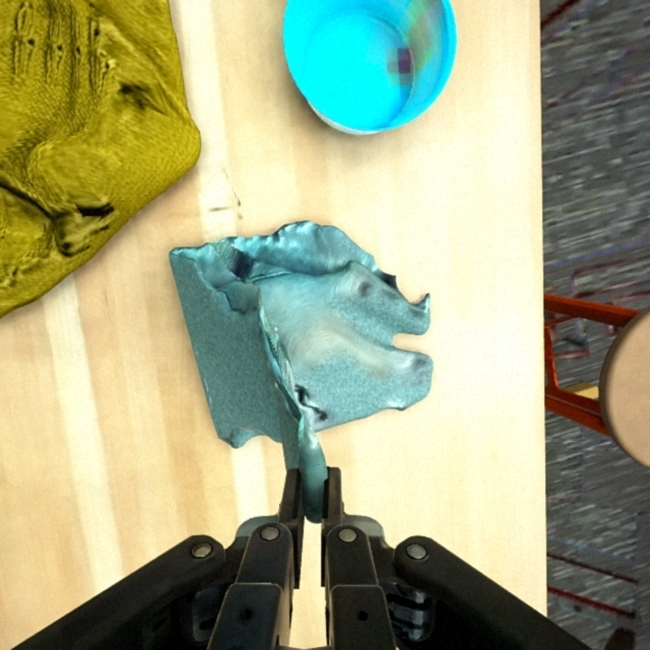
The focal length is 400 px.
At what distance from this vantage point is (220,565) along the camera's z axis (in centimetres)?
10.2

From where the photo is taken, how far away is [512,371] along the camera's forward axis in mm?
358

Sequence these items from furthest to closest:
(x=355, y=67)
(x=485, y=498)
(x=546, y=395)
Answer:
(x=546, y=395)
(x=485, y=498)
(x=355, y=67)

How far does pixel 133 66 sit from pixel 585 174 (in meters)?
1.492

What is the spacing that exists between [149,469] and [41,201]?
0.737 feet

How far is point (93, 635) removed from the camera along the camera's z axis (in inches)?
3.17

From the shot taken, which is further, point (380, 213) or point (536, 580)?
point (536, 580)

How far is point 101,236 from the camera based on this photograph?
0.962ft

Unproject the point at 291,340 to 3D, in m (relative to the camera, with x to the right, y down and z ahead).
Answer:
(-0.027, 0.013, 0.320)

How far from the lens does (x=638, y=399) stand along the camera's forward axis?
0.707 m

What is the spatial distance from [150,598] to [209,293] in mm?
201

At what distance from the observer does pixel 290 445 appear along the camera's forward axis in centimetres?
18.4

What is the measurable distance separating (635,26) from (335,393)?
172.4cm

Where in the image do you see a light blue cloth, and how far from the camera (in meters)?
[264, 324], 0.192 meters

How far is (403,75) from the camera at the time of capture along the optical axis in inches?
12.38

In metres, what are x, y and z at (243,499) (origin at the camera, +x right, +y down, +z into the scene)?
(-0.072, 0.154, 0.350)

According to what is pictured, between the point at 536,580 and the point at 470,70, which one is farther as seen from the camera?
the point at 536,580

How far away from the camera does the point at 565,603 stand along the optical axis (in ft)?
4.911
